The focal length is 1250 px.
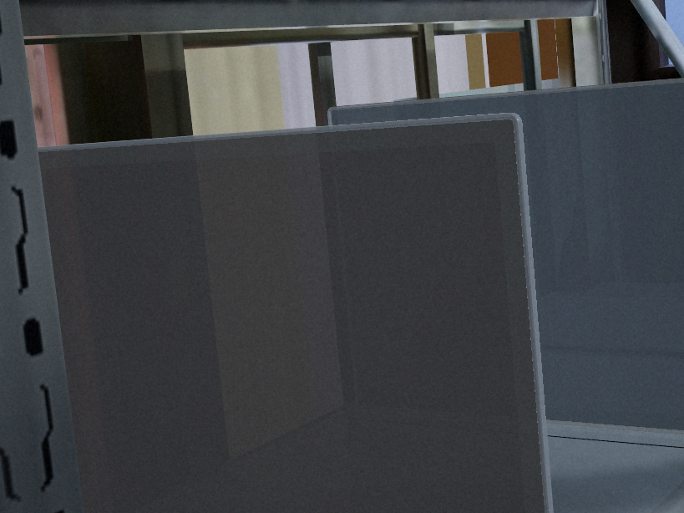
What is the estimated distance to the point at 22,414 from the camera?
0.370 meters

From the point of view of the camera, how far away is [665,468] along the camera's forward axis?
0.983 m

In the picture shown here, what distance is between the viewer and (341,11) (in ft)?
3.979

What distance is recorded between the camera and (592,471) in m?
0.991

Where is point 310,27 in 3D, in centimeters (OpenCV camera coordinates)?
(-3.0, -21.8, 119.1)

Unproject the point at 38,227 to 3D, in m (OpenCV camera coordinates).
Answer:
(-0.091, -0.009, 0.374)

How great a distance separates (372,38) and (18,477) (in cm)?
137.0

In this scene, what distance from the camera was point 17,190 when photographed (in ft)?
1.206

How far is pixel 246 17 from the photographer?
1.091m

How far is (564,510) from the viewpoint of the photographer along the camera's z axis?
0.913 metres

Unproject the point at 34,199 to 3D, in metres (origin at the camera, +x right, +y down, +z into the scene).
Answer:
(-0.092, -0.017, 0.373)

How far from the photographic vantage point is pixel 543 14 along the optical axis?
5.221 feet

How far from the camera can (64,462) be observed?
38.3cm
